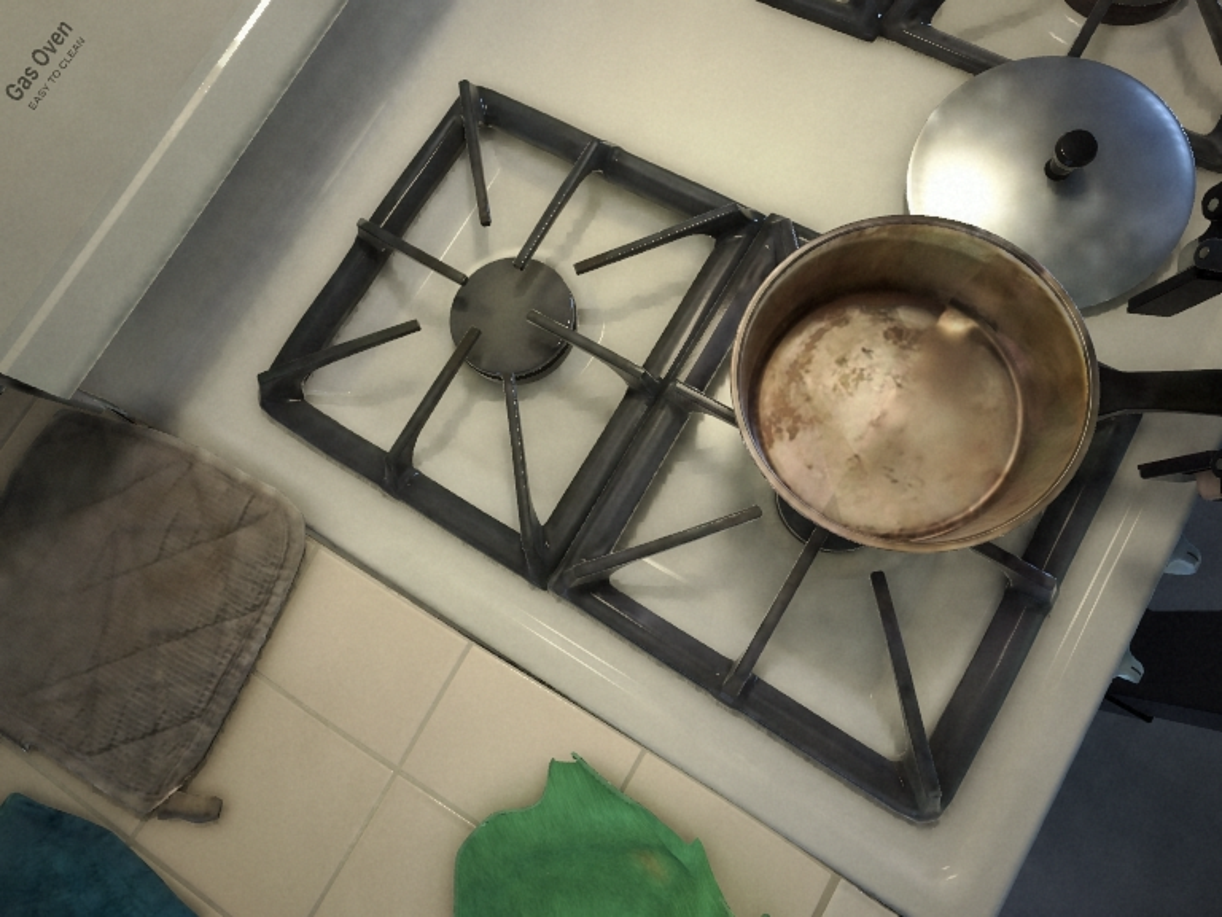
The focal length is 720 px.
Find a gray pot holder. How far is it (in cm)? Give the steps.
Location: (107, 551)
Edge pixels: (73, 770), (180, 439)
Apparent size = √((180 - 73)² + (770 - 439)²) = 348 px
Physical size ≈ 19.4 cm
Depth = focal length · physical size / apparent size = 720 · 19.4 / 348 = 40.1 cm
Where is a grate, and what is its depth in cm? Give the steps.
Location: (381, 241)
Edge pixels: (392, 498), (605, 140)
Apparent size = √((605 - 392)² + (498 - 140)²) = 417 px
Physical size ≈ 25.5 cm
Depth = focal length · physical size / apparent size = 720 · 25.5 / 417 = 44.0 cm
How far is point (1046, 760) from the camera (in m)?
0.363
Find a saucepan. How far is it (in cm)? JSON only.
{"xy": [906, 346], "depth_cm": 38.6}
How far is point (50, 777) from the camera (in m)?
0.415
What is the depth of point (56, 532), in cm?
43.2
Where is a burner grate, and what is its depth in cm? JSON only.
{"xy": [988, 677], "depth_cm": 37.0}
